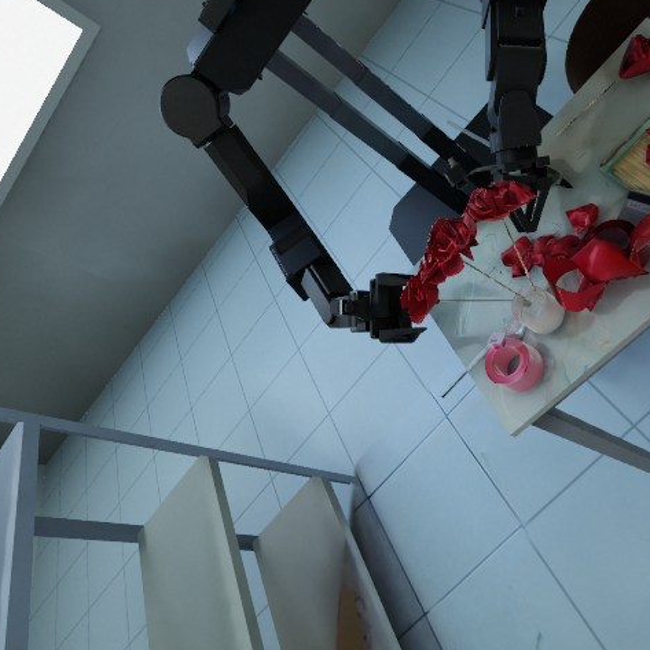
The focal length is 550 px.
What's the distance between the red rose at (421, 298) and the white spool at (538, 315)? 19.4 cm
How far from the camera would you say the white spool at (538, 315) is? 80.1 cm
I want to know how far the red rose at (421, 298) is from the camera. 73.6 cm
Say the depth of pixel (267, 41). 102.5 cm
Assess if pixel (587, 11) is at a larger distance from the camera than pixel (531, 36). yes
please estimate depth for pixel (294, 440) 233.7 cm
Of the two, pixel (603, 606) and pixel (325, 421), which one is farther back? pixel (325, 421)
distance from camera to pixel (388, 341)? 89.7 cm
